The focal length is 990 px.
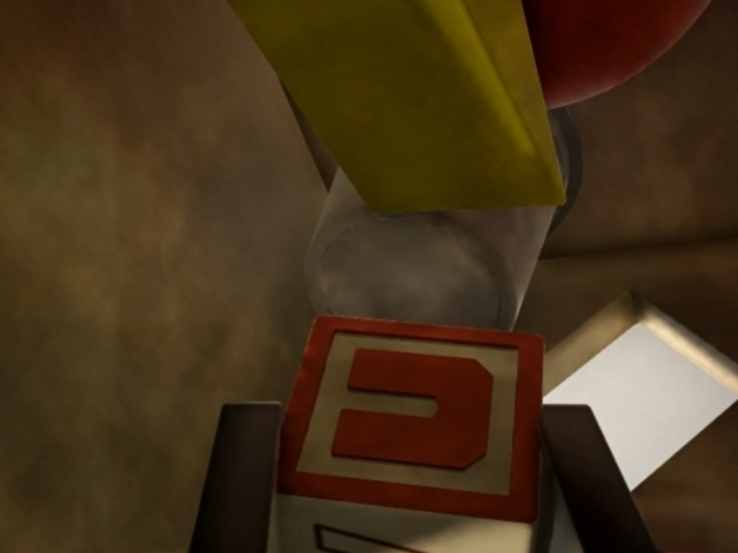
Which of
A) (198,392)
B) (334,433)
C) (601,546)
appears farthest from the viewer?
(198,392)

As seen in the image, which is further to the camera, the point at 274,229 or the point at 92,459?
the point at 274,229

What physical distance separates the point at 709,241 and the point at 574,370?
1.49 inches

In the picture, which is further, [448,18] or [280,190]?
[280,190]

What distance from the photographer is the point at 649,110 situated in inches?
7.26

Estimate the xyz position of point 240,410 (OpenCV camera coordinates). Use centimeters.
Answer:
(-1.5, 1.6, 11.5)

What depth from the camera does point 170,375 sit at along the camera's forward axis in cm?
15.6

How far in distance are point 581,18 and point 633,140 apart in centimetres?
8.2

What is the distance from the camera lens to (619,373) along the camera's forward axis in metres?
0.235

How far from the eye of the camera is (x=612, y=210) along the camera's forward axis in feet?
0.655

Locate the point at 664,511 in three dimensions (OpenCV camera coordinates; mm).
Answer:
(45, 35, 150)

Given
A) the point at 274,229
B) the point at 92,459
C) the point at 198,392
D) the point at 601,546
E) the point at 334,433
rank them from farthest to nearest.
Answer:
the point at 274,229 > the point at 198,392 > the point at 92,459 > the point at 334,433 > the point at 601,546

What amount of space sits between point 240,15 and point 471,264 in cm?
6.5

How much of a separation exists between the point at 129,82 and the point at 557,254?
98 millimetres

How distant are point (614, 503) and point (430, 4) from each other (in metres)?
0.053

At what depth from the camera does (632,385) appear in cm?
23.7

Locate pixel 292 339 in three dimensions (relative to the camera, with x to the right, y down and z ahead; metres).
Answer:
(-0.015, 0.012, 0.194)

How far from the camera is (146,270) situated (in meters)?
0.153

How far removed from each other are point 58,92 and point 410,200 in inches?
2.10

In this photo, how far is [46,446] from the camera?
0.424 ft

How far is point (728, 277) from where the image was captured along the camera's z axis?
188 millimetres

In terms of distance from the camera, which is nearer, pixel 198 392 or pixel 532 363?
pixel 532 363

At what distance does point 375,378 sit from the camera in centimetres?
12.0
